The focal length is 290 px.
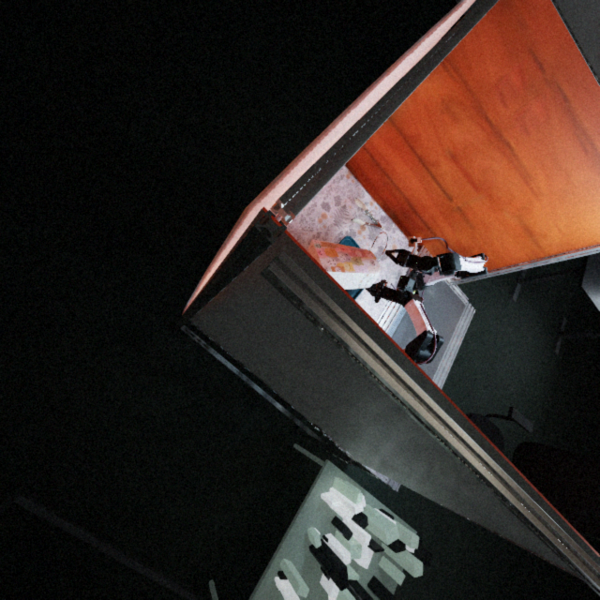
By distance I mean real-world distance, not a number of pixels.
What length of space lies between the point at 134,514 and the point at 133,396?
62.3 centimetres

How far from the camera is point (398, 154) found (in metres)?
1.501

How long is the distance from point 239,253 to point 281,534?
2197mm

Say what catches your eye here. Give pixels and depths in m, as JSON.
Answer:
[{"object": "paper bag", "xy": [343, 263], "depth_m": 1.259}]

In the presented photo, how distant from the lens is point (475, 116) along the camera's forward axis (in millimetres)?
1200

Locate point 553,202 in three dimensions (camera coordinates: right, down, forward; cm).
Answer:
(109.9, -42.0, 127.0)

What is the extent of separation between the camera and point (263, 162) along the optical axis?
2310 mm

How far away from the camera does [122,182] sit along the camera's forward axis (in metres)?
1.836

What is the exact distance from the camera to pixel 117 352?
1.680m

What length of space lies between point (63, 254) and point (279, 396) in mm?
1448

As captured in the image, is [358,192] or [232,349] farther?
[358,192]

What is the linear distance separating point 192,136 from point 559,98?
6.666 feet

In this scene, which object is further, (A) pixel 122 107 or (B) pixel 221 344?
(A) pixel 122 107

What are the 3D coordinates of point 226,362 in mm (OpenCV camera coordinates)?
(-446, 378, 1776)

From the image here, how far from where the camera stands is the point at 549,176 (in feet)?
3.965

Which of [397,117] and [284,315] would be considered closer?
[284,315]

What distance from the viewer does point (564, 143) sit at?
1.106 m

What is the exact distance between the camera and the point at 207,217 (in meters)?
2.040
